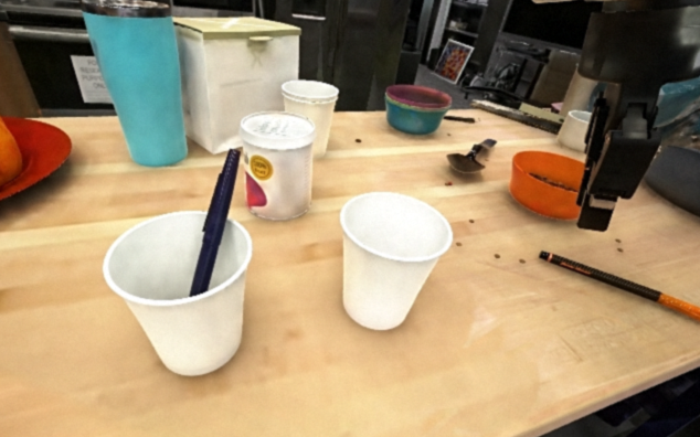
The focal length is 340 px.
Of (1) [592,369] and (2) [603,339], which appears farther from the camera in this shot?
(2) [603,339]

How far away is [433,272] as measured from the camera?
336 mm

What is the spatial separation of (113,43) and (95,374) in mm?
316

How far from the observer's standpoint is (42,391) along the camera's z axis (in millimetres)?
200

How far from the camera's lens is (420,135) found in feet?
2.051

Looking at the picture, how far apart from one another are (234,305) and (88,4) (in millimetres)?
341

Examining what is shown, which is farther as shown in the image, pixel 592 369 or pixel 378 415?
pixel 592 369

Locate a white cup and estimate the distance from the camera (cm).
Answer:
(396, 240), 29.0 cm

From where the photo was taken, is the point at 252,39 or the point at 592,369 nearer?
the point at 592,369

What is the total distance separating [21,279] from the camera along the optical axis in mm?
262

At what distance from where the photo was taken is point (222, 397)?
8.39 inches

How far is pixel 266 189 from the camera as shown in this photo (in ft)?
1.132

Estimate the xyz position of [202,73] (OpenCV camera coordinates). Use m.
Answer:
(-0.186, -0.182, 0.414)

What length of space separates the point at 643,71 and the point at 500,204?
239 millimetres

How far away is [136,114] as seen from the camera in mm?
381

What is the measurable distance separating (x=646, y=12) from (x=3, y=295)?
494mm

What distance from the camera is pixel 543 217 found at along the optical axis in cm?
44.7

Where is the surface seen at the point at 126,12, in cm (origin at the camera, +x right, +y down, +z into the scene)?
(-22.2, -20.4, 32.2)
